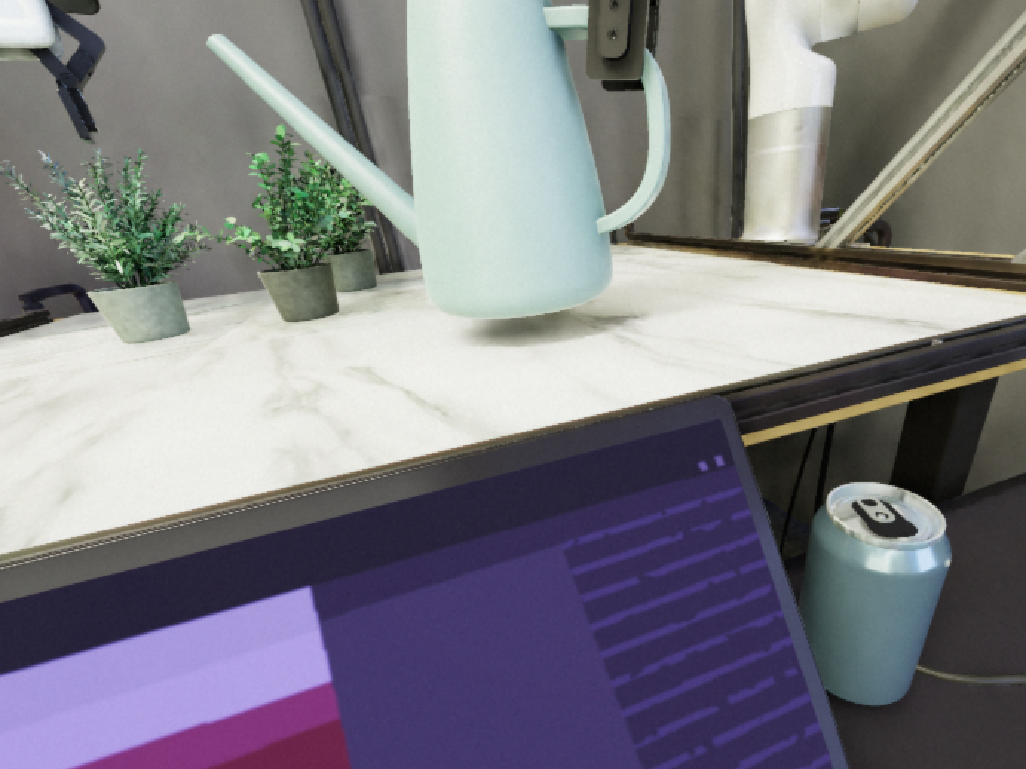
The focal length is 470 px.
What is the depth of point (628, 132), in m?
0.983
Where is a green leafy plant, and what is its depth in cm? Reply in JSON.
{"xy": [309, 299], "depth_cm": 47.4}
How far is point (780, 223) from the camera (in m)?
0.603
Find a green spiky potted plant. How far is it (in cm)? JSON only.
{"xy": [134, 305], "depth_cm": 44.0}
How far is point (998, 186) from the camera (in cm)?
72.5
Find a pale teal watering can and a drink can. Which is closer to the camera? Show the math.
Pale teal watering can: pixel (492, 248), depth ≈ 27.8 cm
Drink can: pixel (861, 554), depth ≈ 23.6 cm
Comparison: 23.6 < 27.8
Answer: drink can
